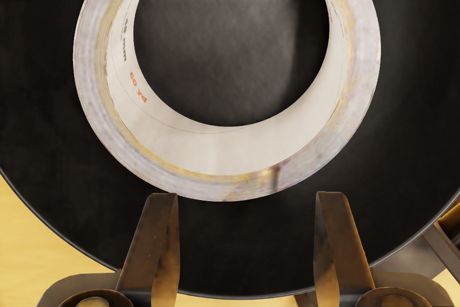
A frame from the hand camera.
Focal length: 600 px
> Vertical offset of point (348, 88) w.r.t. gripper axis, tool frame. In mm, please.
Up by 12 millimetres.
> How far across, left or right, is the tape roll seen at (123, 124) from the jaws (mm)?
Left by 41 millimetres.
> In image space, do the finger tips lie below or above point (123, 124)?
Below.
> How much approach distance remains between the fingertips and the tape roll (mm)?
Around 69 millimetres.
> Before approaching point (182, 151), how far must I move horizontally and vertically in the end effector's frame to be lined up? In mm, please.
Left by 24 millimetres; down by 15 millimetres.
